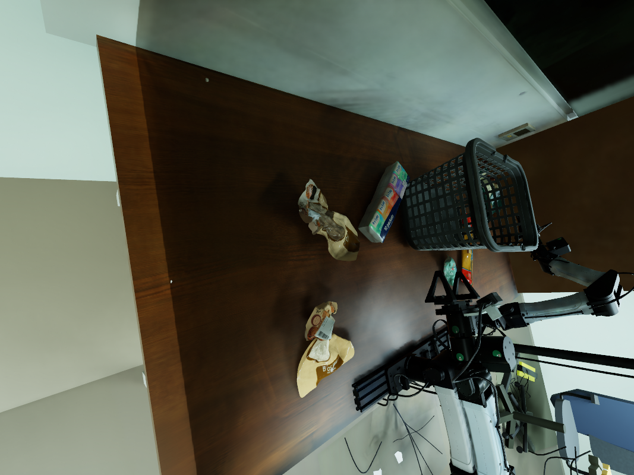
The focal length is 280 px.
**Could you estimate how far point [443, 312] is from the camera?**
The camera is 24.9 in from point [443, 312].

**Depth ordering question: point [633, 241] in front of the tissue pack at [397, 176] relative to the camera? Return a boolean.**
false

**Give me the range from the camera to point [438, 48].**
Roughly 24.3 in.

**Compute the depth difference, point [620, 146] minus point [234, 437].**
About 22.9 in.

